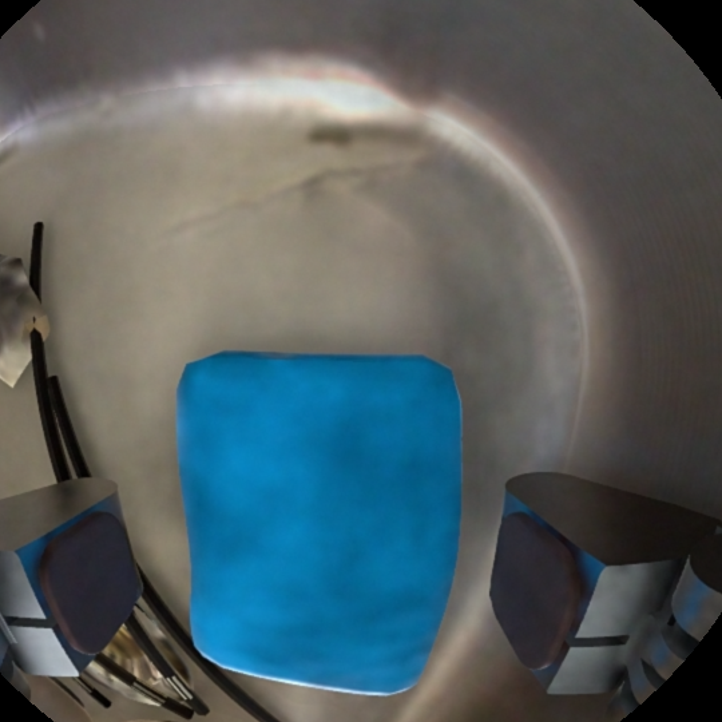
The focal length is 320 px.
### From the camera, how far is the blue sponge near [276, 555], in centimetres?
Roughly 6.3 centimetres from the viewpoint.

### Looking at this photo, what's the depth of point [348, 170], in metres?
About 0.090 metres from the camera.

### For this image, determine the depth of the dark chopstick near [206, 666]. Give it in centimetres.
It's 7.4 centimetres away.

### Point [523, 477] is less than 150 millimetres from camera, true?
Yep

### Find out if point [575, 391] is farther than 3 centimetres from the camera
Yep

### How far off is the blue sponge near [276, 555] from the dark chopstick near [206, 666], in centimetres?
Around 8.8 centimetres.

